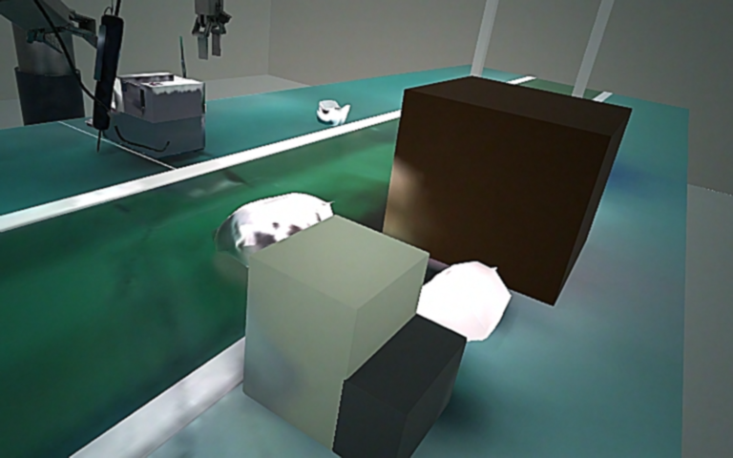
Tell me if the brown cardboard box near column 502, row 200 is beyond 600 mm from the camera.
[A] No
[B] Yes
[B] Yes
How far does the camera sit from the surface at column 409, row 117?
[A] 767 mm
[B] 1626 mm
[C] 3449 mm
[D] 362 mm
[A] 767 mm
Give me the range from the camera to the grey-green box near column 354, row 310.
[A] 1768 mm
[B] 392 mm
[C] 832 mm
[B] 392 mm
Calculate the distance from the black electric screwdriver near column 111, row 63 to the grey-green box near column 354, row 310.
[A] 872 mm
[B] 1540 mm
[A] 872 mm
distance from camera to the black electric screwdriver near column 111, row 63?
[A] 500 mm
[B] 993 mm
[B] 993 mm
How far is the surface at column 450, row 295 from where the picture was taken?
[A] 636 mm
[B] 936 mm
[A] 636 mm
